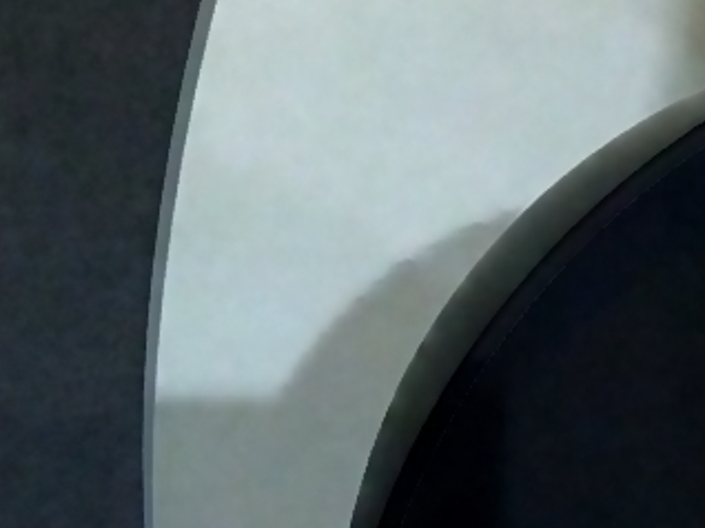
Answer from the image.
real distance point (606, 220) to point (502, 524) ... 4in
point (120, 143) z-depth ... 42in
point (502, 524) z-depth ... 9in
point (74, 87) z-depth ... 41in
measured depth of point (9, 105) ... 41in
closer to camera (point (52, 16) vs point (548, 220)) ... Point (548, 220)
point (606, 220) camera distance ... 6in
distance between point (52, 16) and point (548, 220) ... 36in
